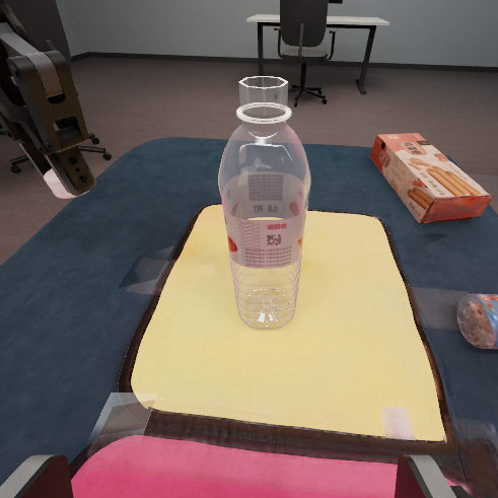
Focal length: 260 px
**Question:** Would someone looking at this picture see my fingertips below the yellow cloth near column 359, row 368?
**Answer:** yes

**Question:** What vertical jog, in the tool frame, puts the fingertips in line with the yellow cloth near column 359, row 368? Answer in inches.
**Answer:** 3.6 in down

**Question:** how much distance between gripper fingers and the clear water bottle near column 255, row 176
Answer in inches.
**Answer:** 4.9 in

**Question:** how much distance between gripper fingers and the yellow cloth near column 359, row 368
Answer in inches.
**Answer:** 8.1 in

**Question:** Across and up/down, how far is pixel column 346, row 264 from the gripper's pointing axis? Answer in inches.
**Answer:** 4.1 in right, 0.8 in down

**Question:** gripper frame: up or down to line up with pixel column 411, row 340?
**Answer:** down

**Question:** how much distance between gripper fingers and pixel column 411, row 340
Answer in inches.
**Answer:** 9.8 in

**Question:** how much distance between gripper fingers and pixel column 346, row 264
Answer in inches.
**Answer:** 11.4 in

